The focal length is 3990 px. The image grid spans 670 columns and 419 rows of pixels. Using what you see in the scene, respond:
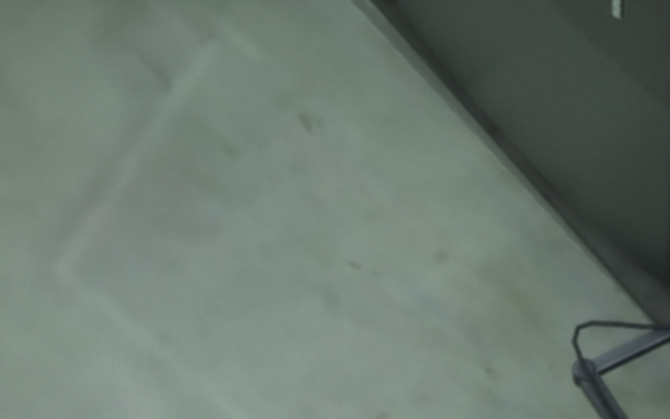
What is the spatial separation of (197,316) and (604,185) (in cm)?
65.2

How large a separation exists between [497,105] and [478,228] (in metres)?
0.198

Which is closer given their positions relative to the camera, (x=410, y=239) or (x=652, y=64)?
(x=652, y=64)

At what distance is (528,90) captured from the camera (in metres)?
5.670

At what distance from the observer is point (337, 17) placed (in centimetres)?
607.4

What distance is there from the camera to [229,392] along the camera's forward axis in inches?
230.41

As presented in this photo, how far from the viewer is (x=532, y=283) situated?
588.8 centimetres

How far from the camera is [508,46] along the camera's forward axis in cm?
561.0

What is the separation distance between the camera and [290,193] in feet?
19.578

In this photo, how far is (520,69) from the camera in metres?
5.633

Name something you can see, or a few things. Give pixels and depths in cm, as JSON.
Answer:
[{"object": "dark grey door", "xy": [620, 160], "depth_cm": 555.1}]

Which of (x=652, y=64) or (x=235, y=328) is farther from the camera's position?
(x=235, y=328)

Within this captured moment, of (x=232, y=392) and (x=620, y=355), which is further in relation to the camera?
(x=232, y=392)

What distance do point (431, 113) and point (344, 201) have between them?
0.191 m

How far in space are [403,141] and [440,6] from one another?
0.284m

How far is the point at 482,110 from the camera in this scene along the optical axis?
5.933 m

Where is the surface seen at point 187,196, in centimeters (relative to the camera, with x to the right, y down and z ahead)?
(-22.1, -1.9, 597.6)

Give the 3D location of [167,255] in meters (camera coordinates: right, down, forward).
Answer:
(-0.250, 0.069, 5.942)
